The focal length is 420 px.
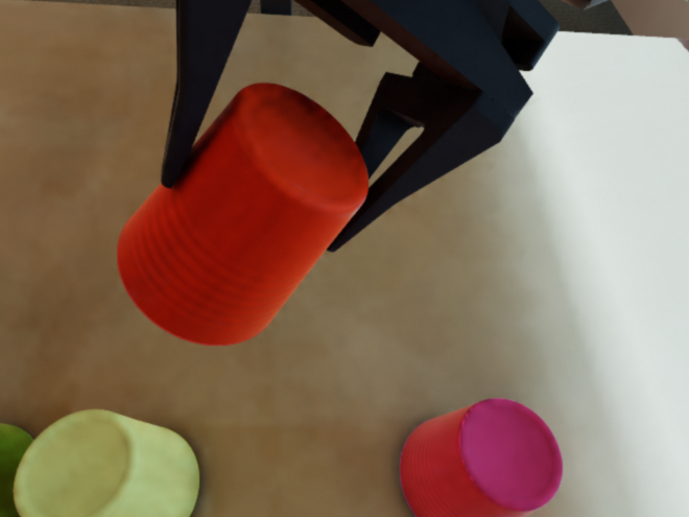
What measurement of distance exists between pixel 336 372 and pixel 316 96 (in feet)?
1.095

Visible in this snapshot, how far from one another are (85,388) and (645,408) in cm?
40.4

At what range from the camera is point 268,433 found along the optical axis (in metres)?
0.277

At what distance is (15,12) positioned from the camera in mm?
543

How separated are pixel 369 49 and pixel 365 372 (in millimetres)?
443

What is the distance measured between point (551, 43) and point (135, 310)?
64.9 centimetres

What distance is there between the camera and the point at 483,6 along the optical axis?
122 mm

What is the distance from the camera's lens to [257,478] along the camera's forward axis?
0.261m

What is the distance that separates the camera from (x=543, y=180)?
0.452 meters

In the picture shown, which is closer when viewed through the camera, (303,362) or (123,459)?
(123,459)

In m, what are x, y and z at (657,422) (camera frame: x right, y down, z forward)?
(0.228, 0.120, 0.310)

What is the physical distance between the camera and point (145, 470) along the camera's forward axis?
19.2 cm

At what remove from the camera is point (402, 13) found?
113mm

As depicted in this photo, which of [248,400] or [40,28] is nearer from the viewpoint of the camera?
[248,400]

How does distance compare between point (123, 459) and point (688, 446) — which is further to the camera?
point (688, 446)

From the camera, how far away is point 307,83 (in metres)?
0.513

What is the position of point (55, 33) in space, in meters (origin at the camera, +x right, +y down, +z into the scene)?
(-0.358, -0.277, 0.523)

